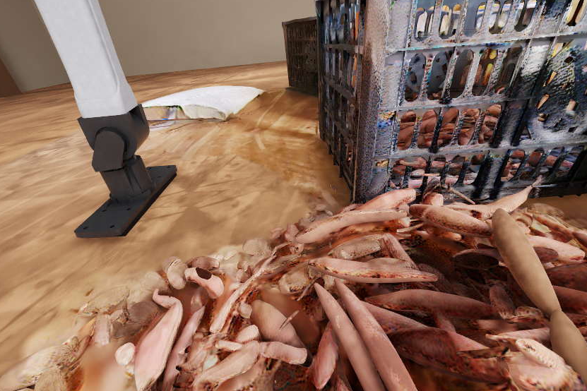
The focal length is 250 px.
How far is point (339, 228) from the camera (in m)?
0.272
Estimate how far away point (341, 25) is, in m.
0.349
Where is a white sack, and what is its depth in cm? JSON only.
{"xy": [220, 105], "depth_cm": 81.6}
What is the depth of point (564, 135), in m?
0.296
